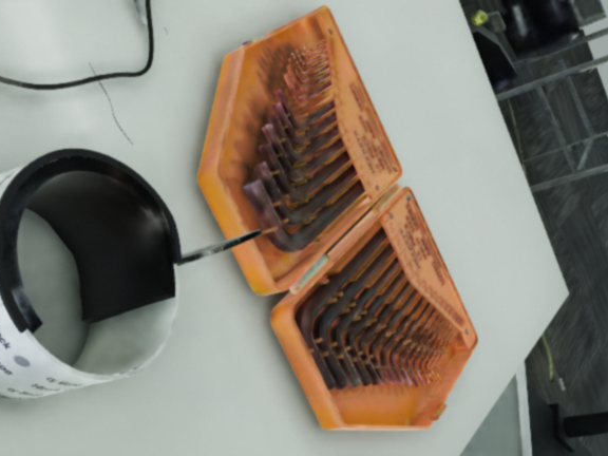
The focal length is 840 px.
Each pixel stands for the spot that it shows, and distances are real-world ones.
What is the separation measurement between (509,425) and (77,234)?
583 mm

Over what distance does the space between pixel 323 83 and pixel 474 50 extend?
12.01 inches

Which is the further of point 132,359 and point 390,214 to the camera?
point 390,214

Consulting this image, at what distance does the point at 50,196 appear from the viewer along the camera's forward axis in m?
0.346

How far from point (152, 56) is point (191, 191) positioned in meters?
0.074

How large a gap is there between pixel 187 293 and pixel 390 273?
17.8cm

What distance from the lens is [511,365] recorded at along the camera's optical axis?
0.704 m

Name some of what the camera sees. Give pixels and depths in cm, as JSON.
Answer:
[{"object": "orange tool case", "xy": [311, 168], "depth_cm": 51.3}, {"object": "black-white tape roll", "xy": [132, 297], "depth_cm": 34.7}, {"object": "thin dark panel", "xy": [235, 240], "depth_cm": 37.5}]

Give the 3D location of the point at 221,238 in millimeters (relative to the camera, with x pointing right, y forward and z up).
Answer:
(-45, 453, -5)

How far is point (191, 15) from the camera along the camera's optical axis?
482 mm

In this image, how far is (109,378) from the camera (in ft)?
0.982

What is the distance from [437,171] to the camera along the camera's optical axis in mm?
688

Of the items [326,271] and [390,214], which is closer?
[326,271]

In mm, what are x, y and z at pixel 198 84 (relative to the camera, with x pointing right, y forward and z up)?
(-59, 471, 81)

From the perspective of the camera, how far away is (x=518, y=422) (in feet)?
2.687

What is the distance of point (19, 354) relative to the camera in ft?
0.932

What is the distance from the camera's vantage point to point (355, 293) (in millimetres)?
517

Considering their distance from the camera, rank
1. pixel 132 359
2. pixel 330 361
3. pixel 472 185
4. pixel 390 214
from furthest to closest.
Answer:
1. pixel 472 185
2. pixel 390 214
3. pixel 330 361
4. pixel 132 359
